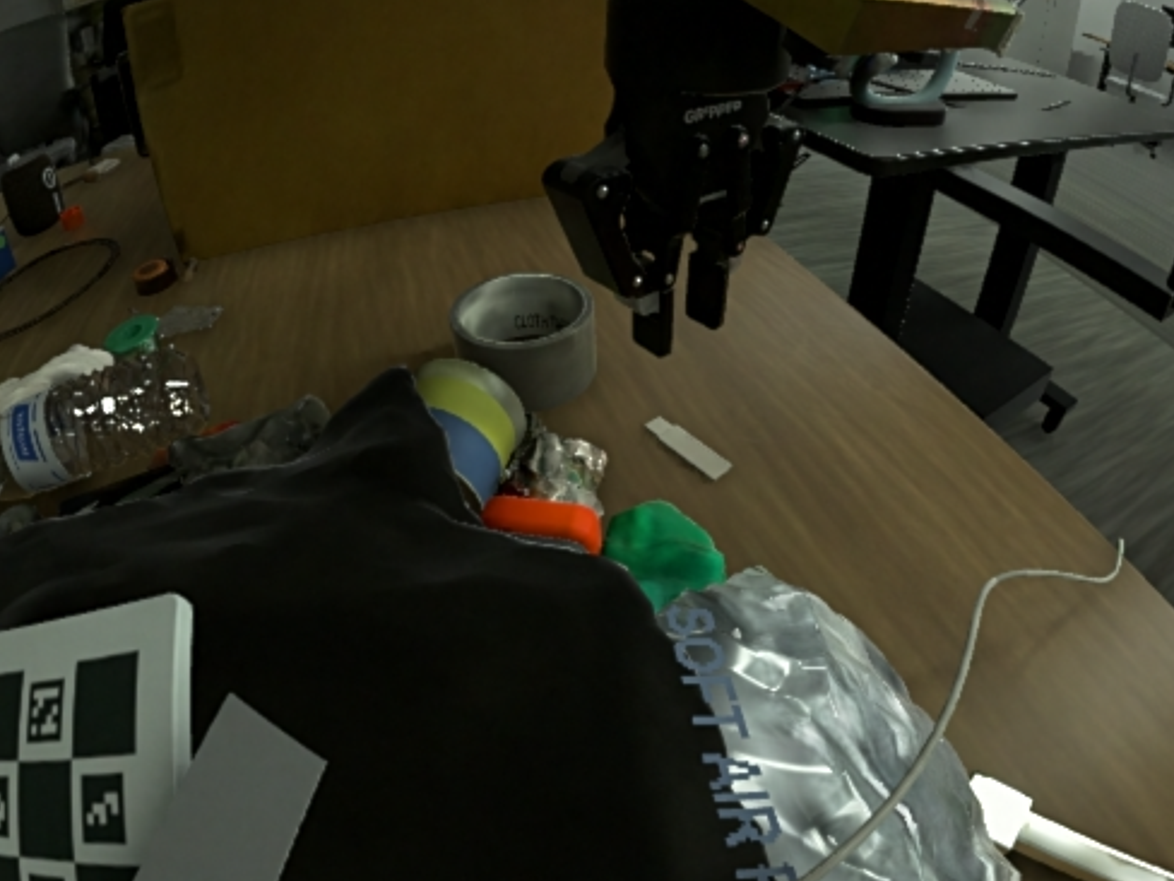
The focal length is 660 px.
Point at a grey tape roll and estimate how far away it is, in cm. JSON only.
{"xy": [561, 309], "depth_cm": 42.6}
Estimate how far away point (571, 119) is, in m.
0.60
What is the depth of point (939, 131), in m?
0.65
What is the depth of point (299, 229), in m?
0.56
